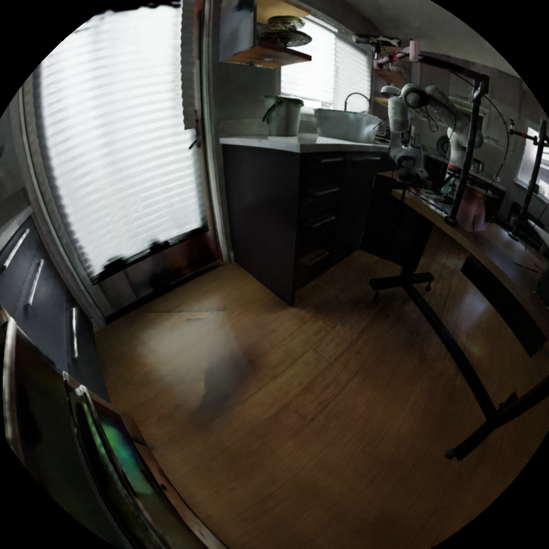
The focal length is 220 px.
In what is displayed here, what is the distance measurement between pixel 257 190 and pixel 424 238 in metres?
1.023

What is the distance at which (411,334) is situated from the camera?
3.660 ft

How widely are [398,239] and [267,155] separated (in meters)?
1.092

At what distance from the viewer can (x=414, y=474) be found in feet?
1.682

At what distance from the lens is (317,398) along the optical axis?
870mm

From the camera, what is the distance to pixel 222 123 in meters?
1.010

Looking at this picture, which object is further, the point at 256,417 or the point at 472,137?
the point at 256,417

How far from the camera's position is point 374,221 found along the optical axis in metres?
1.428

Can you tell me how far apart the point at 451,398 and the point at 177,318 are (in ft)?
5.452

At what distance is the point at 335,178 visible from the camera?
0.981 m

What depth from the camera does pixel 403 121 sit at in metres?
0.724

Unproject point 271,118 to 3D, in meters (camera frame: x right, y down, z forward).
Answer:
(-0.016, -0.821, 0.943)

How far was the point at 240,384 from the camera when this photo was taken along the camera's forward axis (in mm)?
927

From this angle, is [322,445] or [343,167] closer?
[322,445]

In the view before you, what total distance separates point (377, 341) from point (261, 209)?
3.181 ft

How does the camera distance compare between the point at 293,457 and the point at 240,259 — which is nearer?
the point at 293,457

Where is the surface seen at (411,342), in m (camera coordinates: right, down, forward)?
(0.812, 0.405, 1.069)
